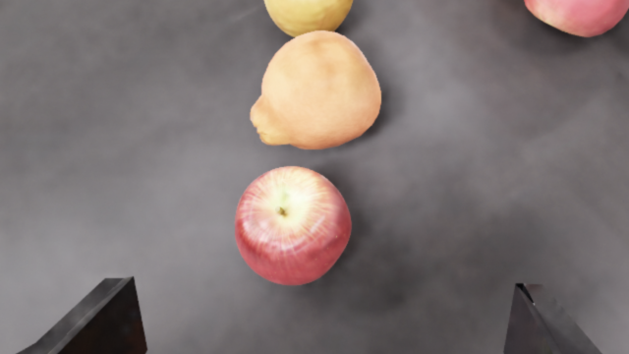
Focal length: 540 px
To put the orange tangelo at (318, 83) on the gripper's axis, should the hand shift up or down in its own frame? down
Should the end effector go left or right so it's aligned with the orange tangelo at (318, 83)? left
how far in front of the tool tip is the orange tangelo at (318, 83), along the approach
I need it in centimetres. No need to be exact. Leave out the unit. 27
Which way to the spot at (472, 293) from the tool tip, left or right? right
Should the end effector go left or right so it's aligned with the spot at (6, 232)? left
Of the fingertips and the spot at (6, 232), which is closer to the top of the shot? the spot at (6, 232)
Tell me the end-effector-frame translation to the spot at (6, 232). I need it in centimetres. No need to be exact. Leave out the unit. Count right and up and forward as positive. -27, -16, 24
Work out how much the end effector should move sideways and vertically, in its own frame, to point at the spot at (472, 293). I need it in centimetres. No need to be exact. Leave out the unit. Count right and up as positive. 8, -19
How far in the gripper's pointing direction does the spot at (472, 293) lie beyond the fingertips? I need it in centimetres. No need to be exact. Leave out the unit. 21
